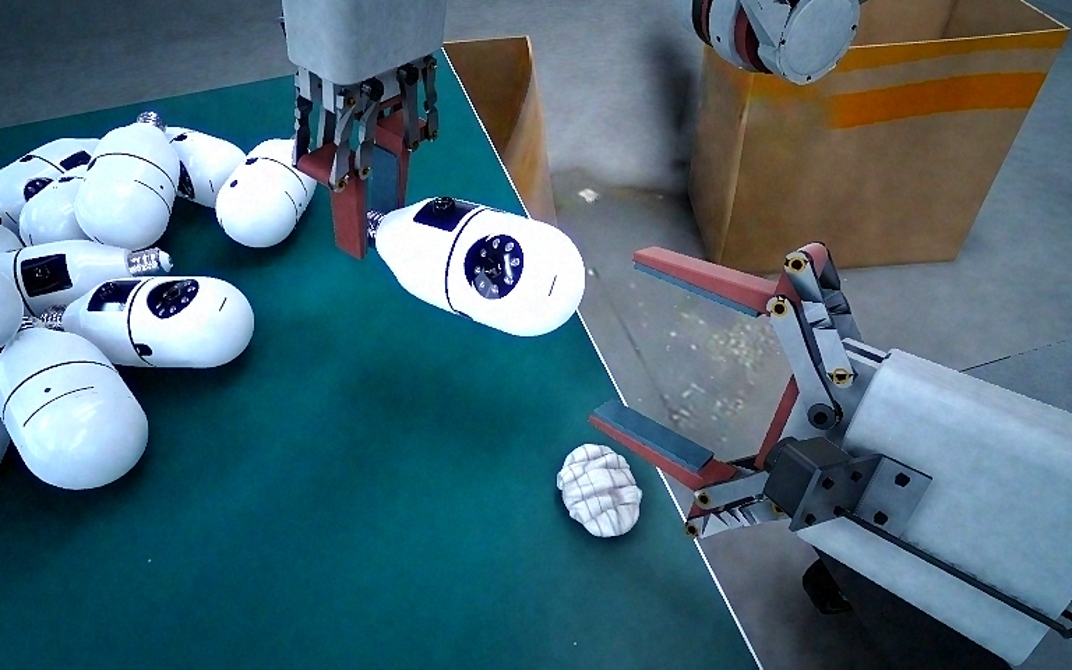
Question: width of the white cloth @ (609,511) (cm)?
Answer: Maybe 4 centimeters.

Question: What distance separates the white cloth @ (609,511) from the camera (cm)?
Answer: Roughly 34 centimeters.

